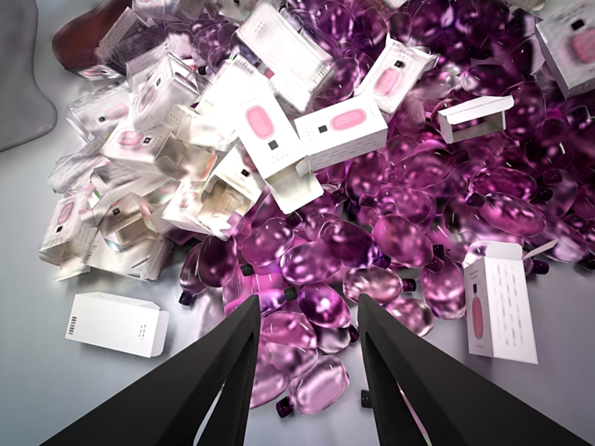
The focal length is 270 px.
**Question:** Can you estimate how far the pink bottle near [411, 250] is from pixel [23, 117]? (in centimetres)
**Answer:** 65.9 cm

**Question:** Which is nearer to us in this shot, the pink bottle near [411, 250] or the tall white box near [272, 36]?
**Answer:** the pink bottle

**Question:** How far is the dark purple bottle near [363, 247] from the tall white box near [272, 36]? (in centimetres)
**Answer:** Best guess: 25.6 cm.

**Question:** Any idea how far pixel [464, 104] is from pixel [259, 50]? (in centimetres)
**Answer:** 23.2 cm or so.

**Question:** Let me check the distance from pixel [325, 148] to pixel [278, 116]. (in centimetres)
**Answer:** About 5.3 cm apart.

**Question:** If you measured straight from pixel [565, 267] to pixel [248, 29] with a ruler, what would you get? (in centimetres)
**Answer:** Somewhere around 42.6 cm.

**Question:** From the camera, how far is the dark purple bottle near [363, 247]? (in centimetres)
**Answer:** Somewhere near 25.0 cm.

